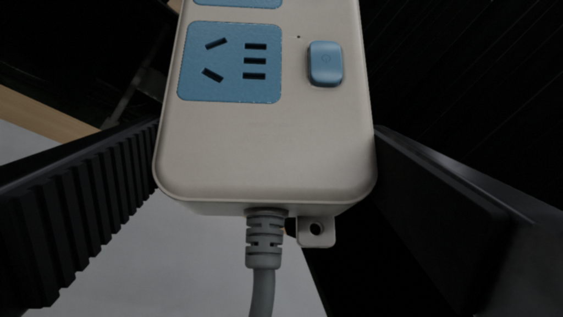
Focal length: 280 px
how far is it the spot at (53,47) to the white power strip at (220,146) 176.2 cm
Find the depth of the white power strip at (220,146). 8.5 cm
Tell me how far into the scene the spot at (53,47) sits, measured from the camera. 136.2 cm
What's the range from the camera to the spot at (473,165)? 128.8 cm
Estimate, in the real 3D scene, the distance from the spot at (300,103) to the spot at (208,271). 29.4 cm
I'd like to know which is nearer the camera: the spot at (324,268) or the spot at (539,135). The spot at (539,135)
is the spot at (208,271) more distant from the lens than the spot at (290,43)
(yes/no) Yes
